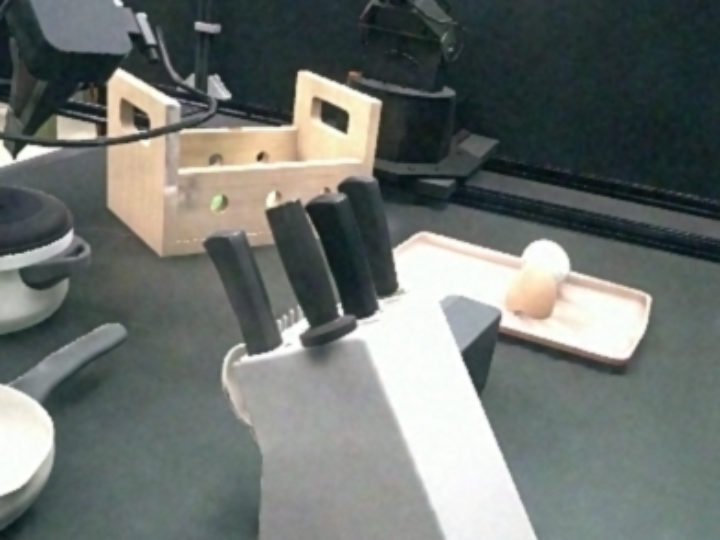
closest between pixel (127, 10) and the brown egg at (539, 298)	pixel (127, 10)
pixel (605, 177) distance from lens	41.7 inches
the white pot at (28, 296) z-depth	21.6 inches
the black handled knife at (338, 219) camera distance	13.1 inches
